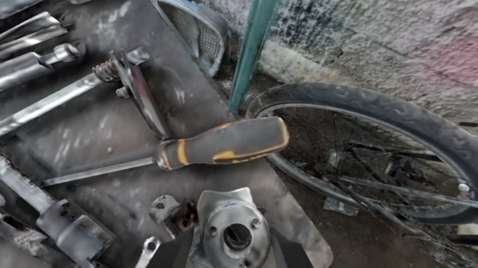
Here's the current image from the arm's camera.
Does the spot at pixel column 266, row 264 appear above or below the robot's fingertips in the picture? The spot at pixel column 266, row 264 appears below the robot's fingertips in the picture.
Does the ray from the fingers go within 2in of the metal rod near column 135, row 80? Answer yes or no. No.
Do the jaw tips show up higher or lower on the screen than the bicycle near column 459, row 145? The jaw tips are lower in the picture.
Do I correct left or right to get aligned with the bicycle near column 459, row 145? Right for the bicycle near column 459, row 145.
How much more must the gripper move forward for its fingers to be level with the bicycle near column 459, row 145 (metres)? 0.182m in the pointing direction.
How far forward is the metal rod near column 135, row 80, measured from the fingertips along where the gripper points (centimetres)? Still 2.0cm.
